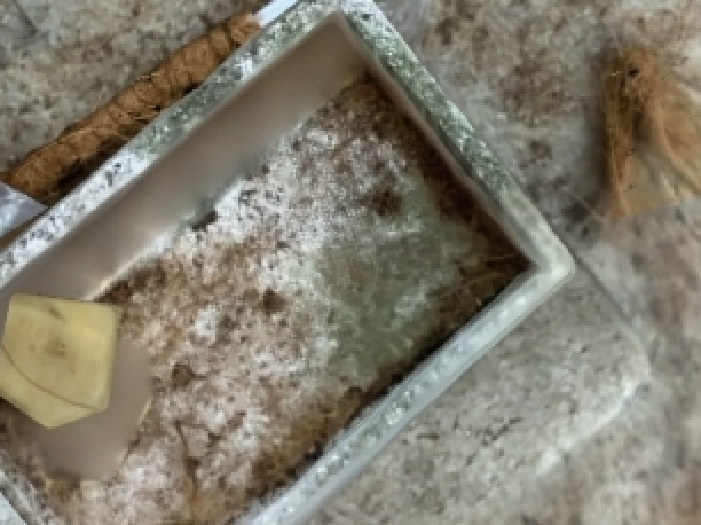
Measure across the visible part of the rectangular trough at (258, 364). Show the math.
Physical size ≈ 21.8 cm
Endpoints: (90, 176), (357, 475)
Size in the image = sqrt((357 - 90)^2 + (475 - 176)^2) = 401 px
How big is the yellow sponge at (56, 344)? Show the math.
Physical size ≈ 7.0 cm
Endpoints: (46, 426), (63, 298)
Size in the image = sqrt((63 - 46)^2 + (426 - 298)^2) = 129 px
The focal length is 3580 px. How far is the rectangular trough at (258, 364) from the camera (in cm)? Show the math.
Distance = focal length * physical size / size in the image = 3580 * 21.8 / 401 = 194.6 cm
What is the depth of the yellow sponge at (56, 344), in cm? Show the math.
Distance = focal length * physical size / size in the image = 3580 * 7.0 / 129 = 194.3 cm
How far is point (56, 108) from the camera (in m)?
2.00
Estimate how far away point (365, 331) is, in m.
2.00
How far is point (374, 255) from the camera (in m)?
2.01
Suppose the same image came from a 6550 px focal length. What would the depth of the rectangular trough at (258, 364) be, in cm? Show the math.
Distance = focal length * physical size / size in the image = 6550 * 21.8 / 401 = 356.1 cm
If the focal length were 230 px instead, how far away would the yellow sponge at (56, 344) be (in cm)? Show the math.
Distance = focal length * physical size / size in the image = 230 * 7.0 / 129 = 12.5 cm
